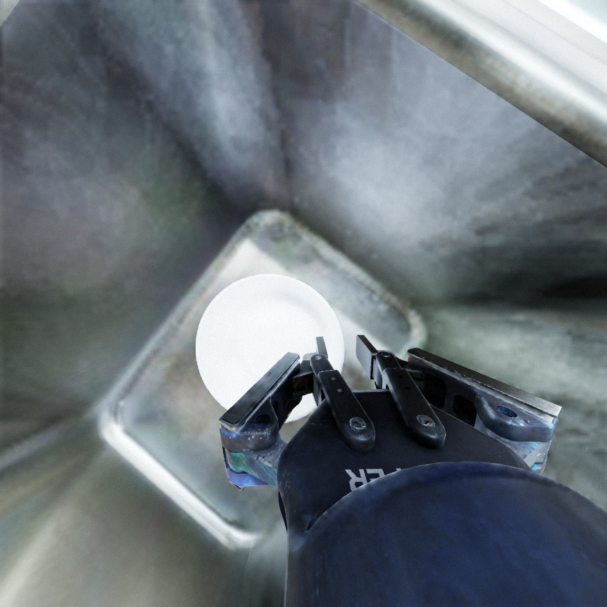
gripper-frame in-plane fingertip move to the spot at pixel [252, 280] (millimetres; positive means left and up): [83, 59]
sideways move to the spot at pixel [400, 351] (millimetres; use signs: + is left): -87
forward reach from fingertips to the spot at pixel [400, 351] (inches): 1.9
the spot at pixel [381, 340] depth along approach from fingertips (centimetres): 5.4
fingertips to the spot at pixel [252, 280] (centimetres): 10.3
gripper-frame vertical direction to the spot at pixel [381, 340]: down
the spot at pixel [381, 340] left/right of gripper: right
